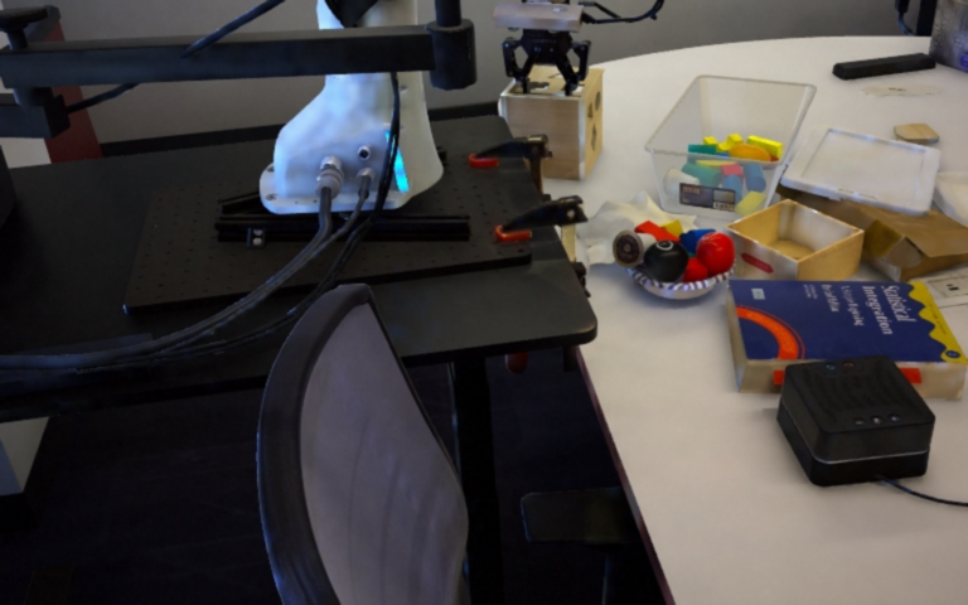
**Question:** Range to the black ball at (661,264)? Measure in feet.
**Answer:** Roughly 4.2ft

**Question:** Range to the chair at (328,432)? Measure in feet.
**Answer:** Roughly 2.7ft

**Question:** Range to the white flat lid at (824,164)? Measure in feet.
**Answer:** Roughly 5.0ft

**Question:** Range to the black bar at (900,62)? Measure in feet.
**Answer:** Roughly 6.5ft

